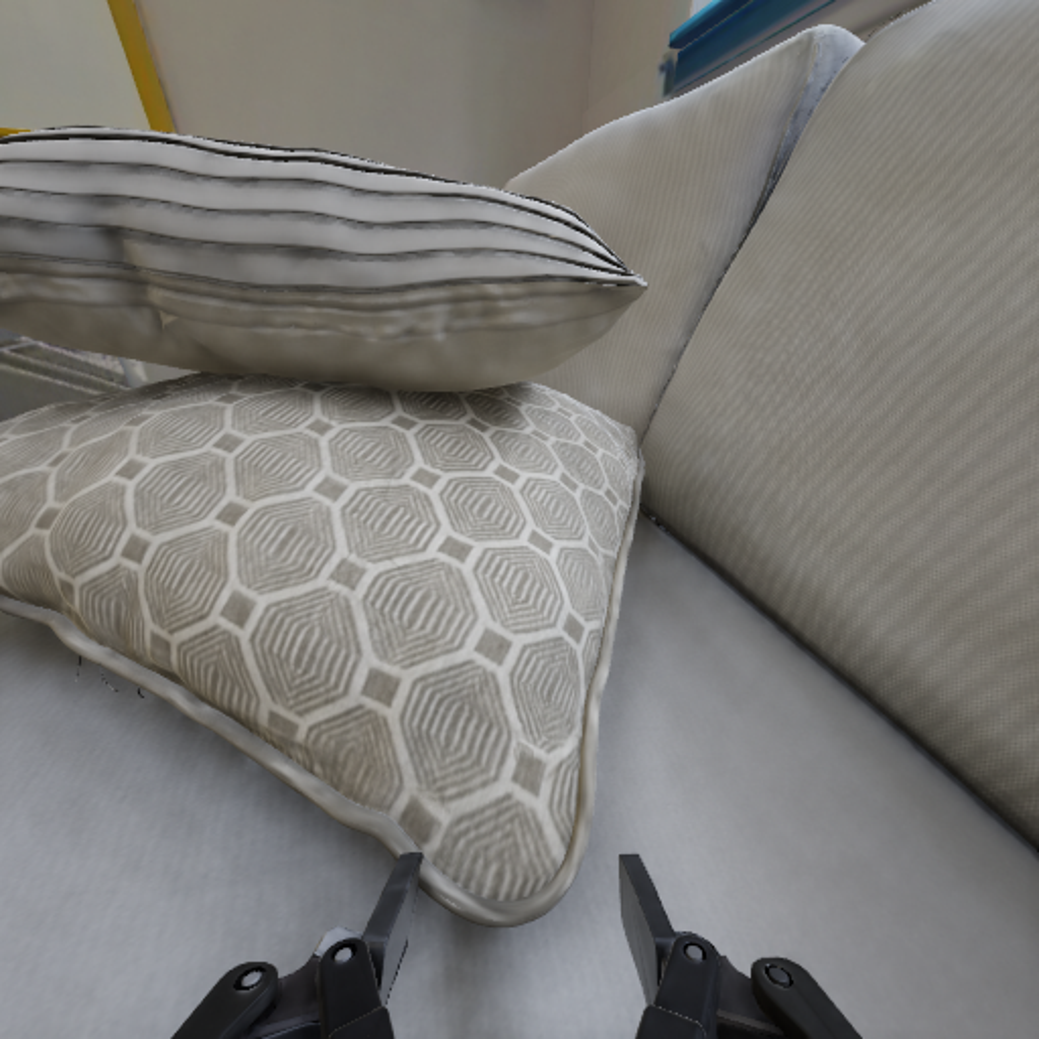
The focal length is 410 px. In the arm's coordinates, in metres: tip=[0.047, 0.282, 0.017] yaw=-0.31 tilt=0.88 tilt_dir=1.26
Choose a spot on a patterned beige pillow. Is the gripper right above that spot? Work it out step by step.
Patterned beige pillow: at (362, 550)
Spot straight below the gripper: (518, 872)
Offset right in the image ≈ -0.065 m
Offset up in the image ≈ 0.083 m
Image right, in the arm's axes = (cos(yaw), sin(yaw)) = (cos(-0.31), sin(-0.31)) = (0.952, -0.305)
Image up, in the arm's axes = (-sin(yaw), cos(yaw)) = (0.305, 0.952)
Move = offset right × image right + offset up × image up = -0.065 × (0.952, -0.305) + 0.083 × (0.305, 0.952) = (-0.037, 0.099) m
Goal = tip + move = (0.047, 0.282) + (-0.037, 0.099) = (0.010, 0.381) m
Length of the move = √((-0.037)² + 0.099²) = 0.106 m
Lined up (within 0.02 m)? 0.106 ≥ 0.02, so no
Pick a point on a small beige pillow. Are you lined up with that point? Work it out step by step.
Small beige pillow: at (317, 295)
Spot straight below the gripper: (518, 872)
Offset right in the image ≈ -0.096 m
Offset up in the image ≈ 0.169 m
Image right, in the arm's axes = (cos(yaw), sin(yaw)) = (cos(-0.31), sin(-0.31)) = (0.952, -0.305)
Image up, in the arm's axes = (-sin(yaw), cos(yaw)) = (0.305, 0.952)
Move = offset right × image right + offset up × image up = -0.096 × (0.952, -0.305) + 0.169 × (0.305, 0.952) = (-0.040, 0.190) m
Goal = tip + move = (0.047, 0.282) + (-0.040, 0.190) = (0.007, 0.472) m
Length of the move = √((-0.040)² + 0.190²) = 0.194 m
Lined up (within 0.02 m)? 0.194 ≥ 0.02, so no
